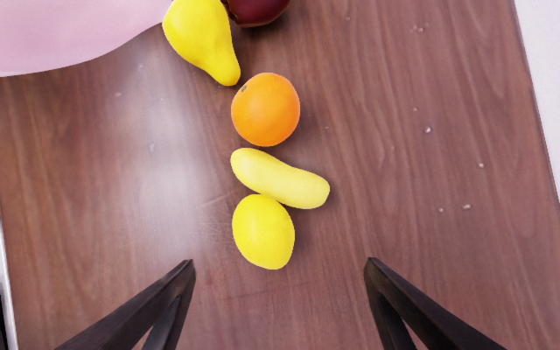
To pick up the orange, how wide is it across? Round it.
0.07 metres.

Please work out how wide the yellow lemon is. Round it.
0.06 metres.

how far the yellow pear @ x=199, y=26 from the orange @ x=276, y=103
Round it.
0.11 metres.

